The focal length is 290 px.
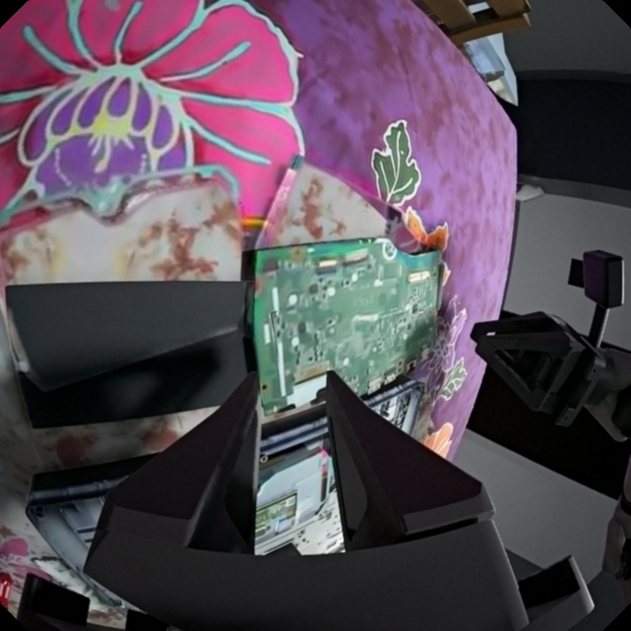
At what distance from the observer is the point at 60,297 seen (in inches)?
3.42

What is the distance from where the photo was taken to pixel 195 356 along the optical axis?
5.21 inches

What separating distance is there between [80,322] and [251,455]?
8.8 centimetres

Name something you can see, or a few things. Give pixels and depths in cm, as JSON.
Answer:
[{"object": "green circuit board", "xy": [358, 319], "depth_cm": 18.4}, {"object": "black rectangular panel", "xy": [149, 360], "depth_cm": 11.8}]

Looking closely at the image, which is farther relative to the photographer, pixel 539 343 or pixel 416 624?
pixel 539 343

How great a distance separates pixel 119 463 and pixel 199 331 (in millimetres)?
86

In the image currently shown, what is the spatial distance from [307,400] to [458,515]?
14.1cm

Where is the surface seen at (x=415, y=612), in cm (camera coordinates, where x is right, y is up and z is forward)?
(1.4, -4.2, 2.4)

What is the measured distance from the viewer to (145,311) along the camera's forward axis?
0.369 ft

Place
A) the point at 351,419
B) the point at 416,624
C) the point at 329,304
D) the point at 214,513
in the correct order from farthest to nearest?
1. the point at 329,304
2. the point at 351,419
3. the point at 214,513
4. the point at 416,624

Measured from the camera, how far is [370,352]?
0.199 m

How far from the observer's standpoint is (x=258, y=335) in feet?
0.471

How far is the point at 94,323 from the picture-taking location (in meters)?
0.099

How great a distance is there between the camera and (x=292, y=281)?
0.148m

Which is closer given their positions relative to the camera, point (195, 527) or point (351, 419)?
point (195, 527)

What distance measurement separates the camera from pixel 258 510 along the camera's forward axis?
145 mm

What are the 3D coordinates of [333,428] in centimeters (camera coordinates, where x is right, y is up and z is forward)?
(0.6, -4.0, 9.9)

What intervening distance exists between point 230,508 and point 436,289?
22.2 centimetres
